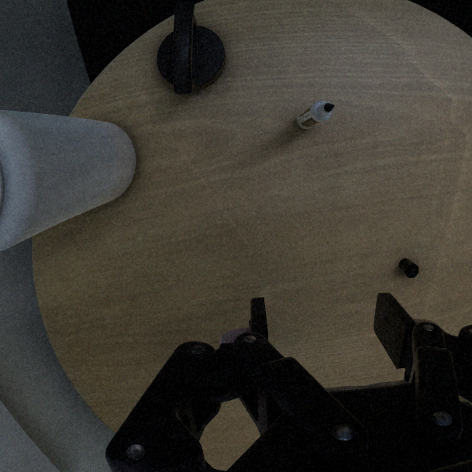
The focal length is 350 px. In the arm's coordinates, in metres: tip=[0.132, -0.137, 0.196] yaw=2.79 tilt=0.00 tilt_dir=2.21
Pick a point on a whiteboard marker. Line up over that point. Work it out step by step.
Whiteboard marker: at (311, 112)
Spot straight below the gripper: (284, 223)
Gap right in the image ≈ 0.014 m
Gap up in the image ≈ 0.109 m
Image right, in the arm's axes = (cos(yaw), sin(yaw)) = (cos(2.79), sin(2.79)) = (-0.939, 0.344)
Image up, in the arm's axes = (-sin(yaw), cos(yaw)) = (-0.344, -0.939)
Move = gap right · image right + gap up · image up = 0.014 · (-0.939, 0.344) + 0.109 · (-0.344, -0.939) = (-0.051, -0.098) m
Goal = tip + move = (0.132, -0.137) + (-0.051, -0.098) = (0.081, -0.235) m
Distance to move = √((-0.051)² + (-0.098)²) = 0.110 m
Already lined up (within 0.02 m)? 0.110 ≥ 0.02, so no
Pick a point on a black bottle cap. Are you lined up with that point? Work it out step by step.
Black bottle cap: at (196, 53)
Spot straight below the gripper: (284, 223)
Gap right in the image ≈ -0.085 m
Gap up in the image ≈ 0.181 m
Image right, in the arm's axes = (cos(yaw), sin(yaw)) = (cos(2.79), sin(2.79)) = (-0.939, 0.344)
Image up, in the arm's axes = (-sin(yaw), cos(yaw)) = (-0.344, -0.939)
Move = gap right · image right + gap up · image up = -0.085 · (-0.939, 0.344) + 0.181 · (-0.344, -0.939) = (0.018, -0.199) m
Goal = tip + move = (0.132, -0.137) + (0.018, -0.199) = (0.150, -0.336) m
Distance to move = √(0.018² + (-0.199)²) = 0.200 m
Lined up (within 0.02 m)? 0.200 ≥ 0.02, so no
